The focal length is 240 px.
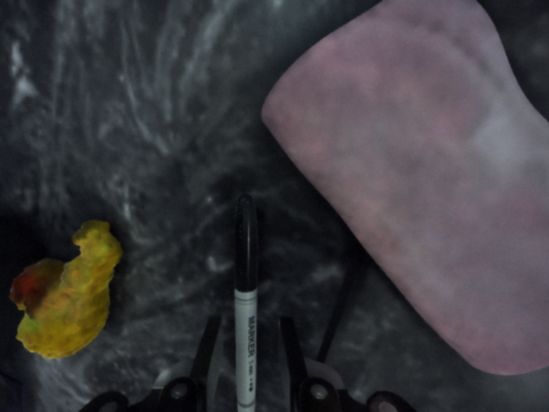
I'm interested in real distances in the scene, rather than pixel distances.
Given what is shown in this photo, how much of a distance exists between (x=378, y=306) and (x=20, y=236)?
23.0 centimetres

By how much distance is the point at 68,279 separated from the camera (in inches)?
4.95

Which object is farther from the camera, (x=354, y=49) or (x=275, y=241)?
(x=275, y=241)

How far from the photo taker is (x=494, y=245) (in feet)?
0.288

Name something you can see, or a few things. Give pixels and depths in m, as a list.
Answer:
- marker (242, 340): 0.130 m
- pink pouch (435, 171): 0.087 m

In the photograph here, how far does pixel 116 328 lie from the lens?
0.160m

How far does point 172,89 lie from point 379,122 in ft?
0.348

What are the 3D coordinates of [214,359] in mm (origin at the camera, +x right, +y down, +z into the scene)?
(-26, 64, 99)

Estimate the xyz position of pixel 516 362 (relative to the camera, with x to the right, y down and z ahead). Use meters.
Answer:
(0.085, 0.055, 0.094)

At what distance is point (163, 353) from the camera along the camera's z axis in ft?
0.513

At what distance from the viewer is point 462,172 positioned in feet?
0.285

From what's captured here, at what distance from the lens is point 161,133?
0.433 feet

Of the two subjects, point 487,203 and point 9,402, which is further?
point 9,402

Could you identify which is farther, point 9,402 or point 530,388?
point 9,402

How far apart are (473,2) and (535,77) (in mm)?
45

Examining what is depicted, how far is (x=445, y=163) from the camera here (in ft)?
0.285

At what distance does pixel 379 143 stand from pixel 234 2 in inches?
3.89

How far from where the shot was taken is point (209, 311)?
145 millimetres
